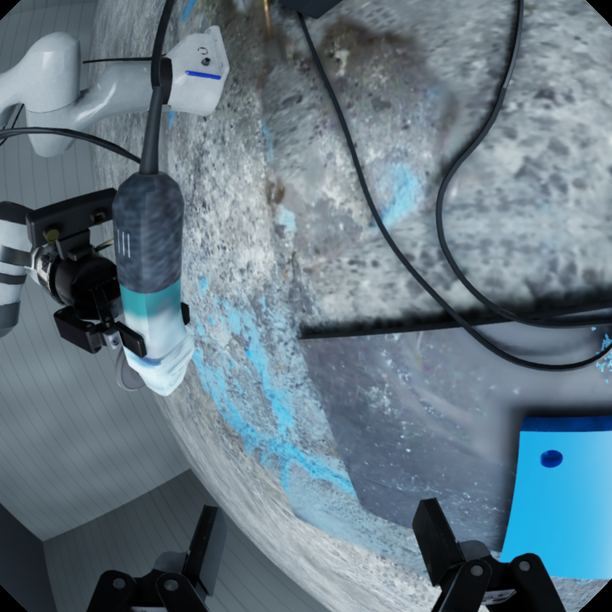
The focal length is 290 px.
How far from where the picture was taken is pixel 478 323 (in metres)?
0.265

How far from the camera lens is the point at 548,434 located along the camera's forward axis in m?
0.201

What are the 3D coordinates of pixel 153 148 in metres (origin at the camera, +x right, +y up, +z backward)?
(-0.102, 0.105, -0.151)

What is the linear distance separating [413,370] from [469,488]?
225 millimetres

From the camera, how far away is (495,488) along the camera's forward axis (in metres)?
0.288

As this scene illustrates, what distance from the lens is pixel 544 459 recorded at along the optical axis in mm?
215

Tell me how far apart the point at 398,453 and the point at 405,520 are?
0.224 m

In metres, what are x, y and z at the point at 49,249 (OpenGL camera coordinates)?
(-0.315, 0.069, -0.246)

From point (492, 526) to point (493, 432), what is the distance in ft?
0.746

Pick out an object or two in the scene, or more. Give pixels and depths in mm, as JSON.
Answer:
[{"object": "black power cord", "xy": [453, 265], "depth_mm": 264}]

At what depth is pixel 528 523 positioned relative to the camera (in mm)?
227

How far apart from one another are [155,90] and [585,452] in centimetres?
48.9

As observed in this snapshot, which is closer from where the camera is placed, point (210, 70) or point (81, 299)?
point (81, 299)

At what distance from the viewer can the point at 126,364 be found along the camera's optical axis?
0.818 feet

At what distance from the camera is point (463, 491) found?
0.333m

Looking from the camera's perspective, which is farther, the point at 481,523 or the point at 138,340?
the point at 481,523

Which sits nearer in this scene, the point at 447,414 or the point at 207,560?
the point at 207,560

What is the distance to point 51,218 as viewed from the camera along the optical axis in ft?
0.656
